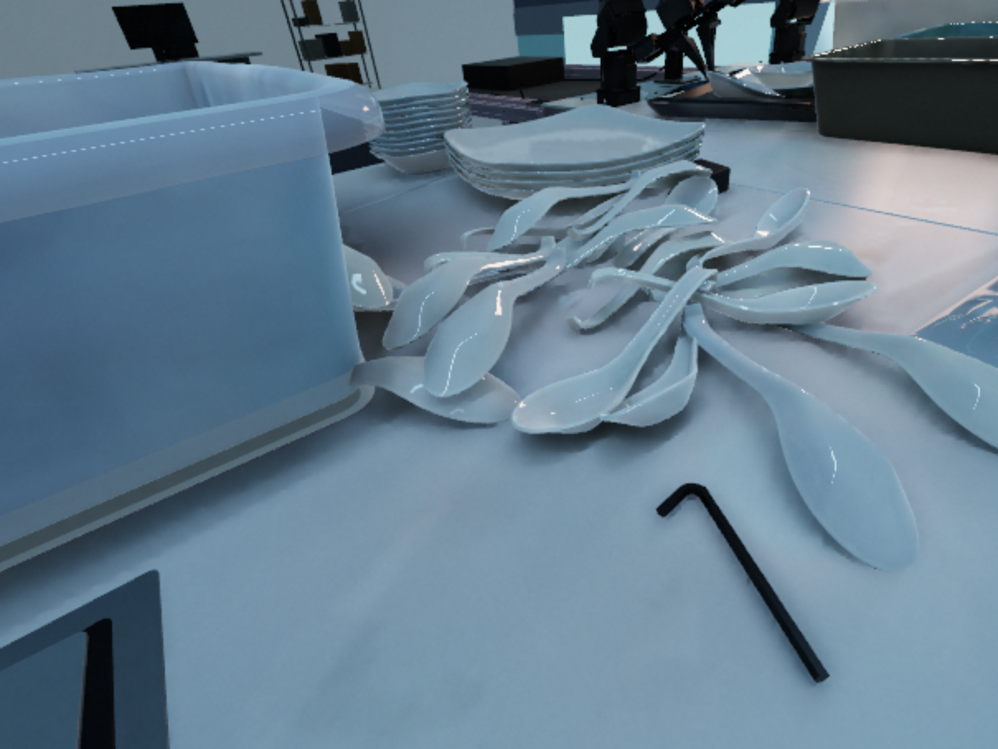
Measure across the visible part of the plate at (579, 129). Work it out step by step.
Actual span ≈ 26.1 cm
Edges: (462, 155), (699, 122)
Span in the image = √((699 - 462)² + (155 - 122)²) = 239 px
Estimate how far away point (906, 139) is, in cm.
61.1
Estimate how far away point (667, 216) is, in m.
0.355
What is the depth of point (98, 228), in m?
0.174
